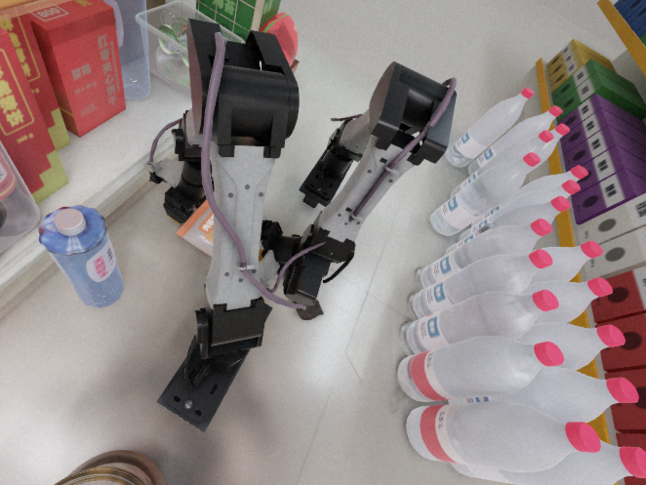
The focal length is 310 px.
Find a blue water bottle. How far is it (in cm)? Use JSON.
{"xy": [100, 278], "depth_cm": 48.7}
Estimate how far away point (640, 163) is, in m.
1.037
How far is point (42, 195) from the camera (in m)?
0.529
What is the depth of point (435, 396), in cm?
60.7
